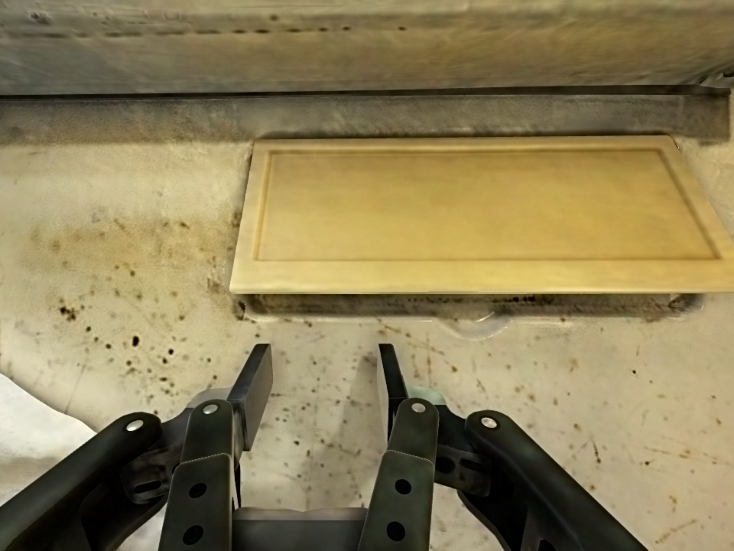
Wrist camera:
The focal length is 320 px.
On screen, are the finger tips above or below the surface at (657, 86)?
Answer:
In the 2D image, the finger tips are below the surface at (657, 86).
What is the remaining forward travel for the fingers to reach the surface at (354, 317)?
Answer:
The forward distance from the fingertips along the tool axis to the surface at (354, 317) is 20 mm.
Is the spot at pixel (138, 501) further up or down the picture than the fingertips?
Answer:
In the picture, the spot at pixel (138, 501) appears further down.
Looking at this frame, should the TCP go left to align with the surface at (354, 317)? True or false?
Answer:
False
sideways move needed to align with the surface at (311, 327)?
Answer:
The arm's lateral step to align the jaws with the surface at (311, 327) is 7 mm left.
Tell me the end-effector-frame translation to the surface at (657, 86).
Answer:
To touch the surface at (657, 86), the robot must shift its gripper 177 mm right, 124 mm up and 70 mm forward.
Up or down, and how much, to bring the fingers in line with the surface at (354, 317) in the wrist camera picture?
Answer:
Aligning the fingers with the surface at (354, 317), as seen in the wrist camera, takes a vertical move of 11 mm up.
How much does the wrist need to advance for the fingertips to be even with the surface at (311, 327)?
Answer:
Measured along the approach axis, the fingertips are short of the surface at (311, 327) by 17 mm.
